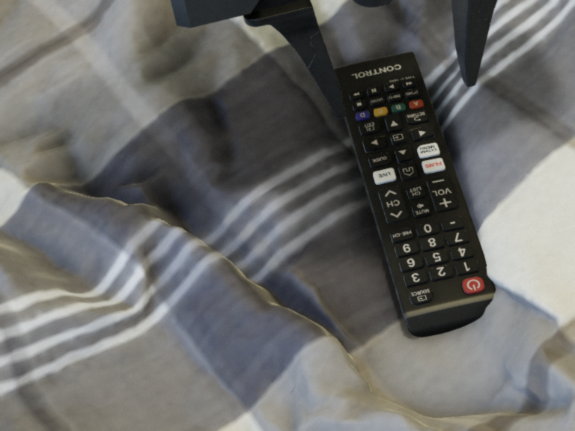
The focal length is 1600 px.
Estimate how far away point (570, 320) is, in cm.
67.5
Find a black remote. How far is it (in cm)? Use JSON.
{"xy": [407, 159], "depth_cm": 75.9}
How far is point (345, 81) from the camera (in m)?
0.800
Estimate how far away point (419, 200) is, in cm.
74.4
